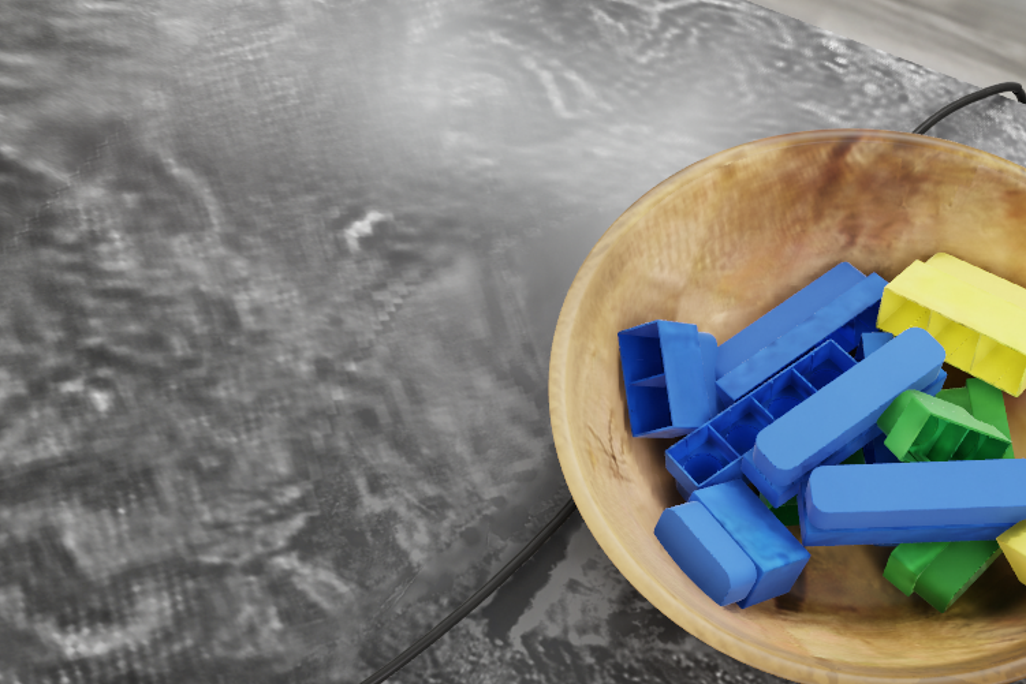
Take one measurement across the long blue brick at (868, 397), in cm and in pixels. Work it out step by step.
True size ≈ 13.2 cm
Endpoints: (751, 482), (941, 345)
Size in pixels = sqrt((941 - 751)^2 + (482 - 345)^2) = 234 px
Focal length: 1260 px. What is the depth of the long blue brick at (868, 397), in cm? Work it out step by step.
Depth = focal length * true size / size in pixels = 1260 * 13.2 / 234 = 71.1 cm
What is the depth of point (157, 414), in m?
0.791
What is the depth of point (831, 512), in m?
0.660
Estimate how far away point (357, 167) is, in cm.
88.0
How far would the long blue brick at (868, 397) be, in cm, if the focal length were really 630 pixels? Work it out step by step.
Depth = focal length * true size / size in pixels = 630 * 13.2 / 234 = 35.5 cm
